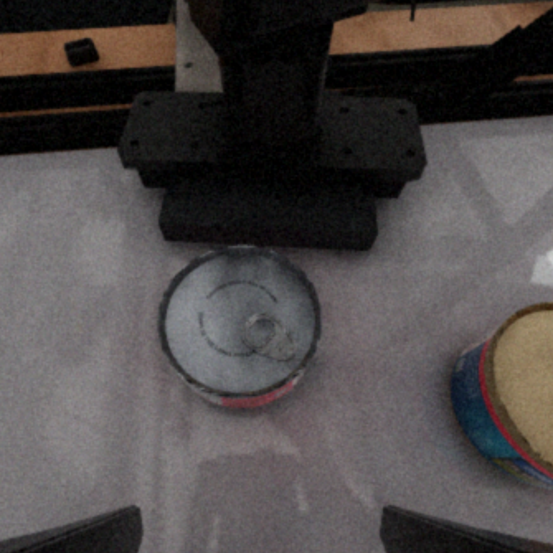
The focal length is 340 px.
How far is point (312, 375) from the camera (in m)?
0.198
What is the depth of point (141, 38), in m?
0.353
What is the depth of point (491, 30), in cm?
35.4
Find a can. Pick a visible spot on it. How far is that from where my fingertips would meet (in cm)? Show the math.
Where the fingertips would meet: at (261, 517), depth ~ 10.5 cm
Can: at (253, 400), depth ~ 17.1 cm
Forward = object depth - fingertip depth = 17.1 - 10.5 = 6.6 cm
Right of the fingertips ~ -0.3 cm
Down from the fingertips ~ -1.6 cm
Distance = sqrt(forward**2 + right**2 + down**2) = sqrt(6.6**2 + (-0.3)**2 + (-1.6)**2) = 6.8 cm
